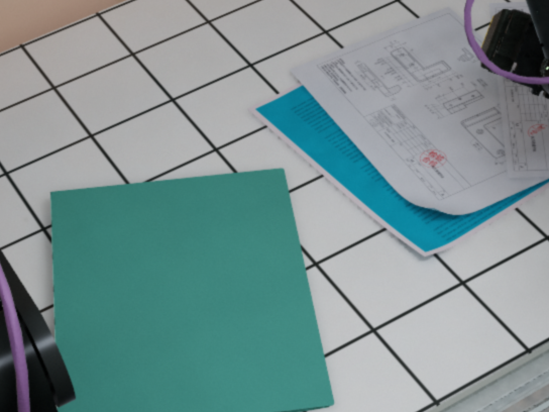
Q1. What's the distance from my viewpoint to the white paper sheet at (429,97) (feet)? Reply in plain English.
A1. As far as I can tell, the white paper sheet at (429,97) is 4.8 ft from the camera.

Q2. For the surface at (66,67) and the surface at (169,320), how much farther from the camera is the first (feet)? Reply in plain English.
A2. The depth of the surface at (66,67) minus the depth of the surface at (169,320) comes out to 1.0 ft.

Q3. How do the surface at (14,155) and the flat green sheet at (221,331) compare, which is closer to the camera? Reply in plain English.
A3. Of the surface at (14,155) and the flat green sheet at (221,331), the shallower in depth is the flat green sheet at (221,331).

Q4. please estimate depth for the blue document at (360,186)
Report lengths in feet. Reply in plain English.
A4. The blue document at (360,186) lies at roughly 4.5 ft from the camera.

